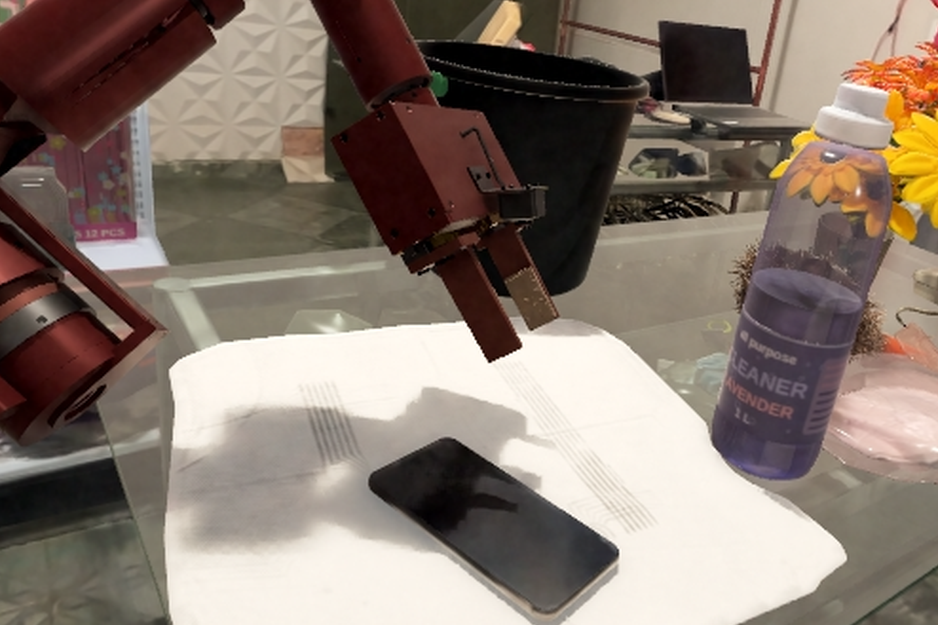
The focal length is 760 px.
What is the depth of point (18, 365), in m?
0.350
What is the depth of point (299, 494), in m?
0.450
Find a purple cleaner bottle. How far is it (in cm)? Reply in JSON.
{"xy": [768, 378], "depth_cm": 51.2}
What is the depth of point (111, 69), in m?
0.383
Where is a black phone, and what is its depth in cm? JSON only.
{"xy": [458, 496], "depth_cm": 45.7}
